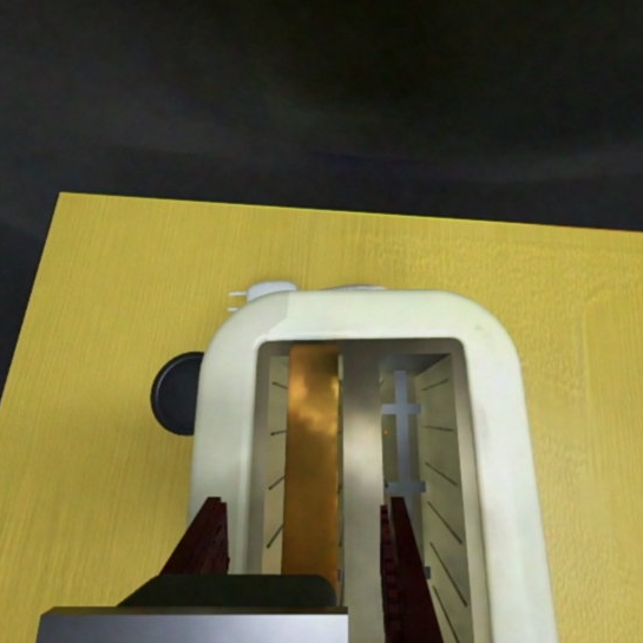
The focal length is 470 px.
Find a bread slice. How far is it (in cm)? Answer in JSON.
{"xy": [312, 435], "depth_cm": 14.8}
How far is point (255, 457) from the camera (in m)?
0.17
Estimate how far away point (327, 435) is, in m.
0.15
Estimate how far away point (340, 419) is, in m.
0.29
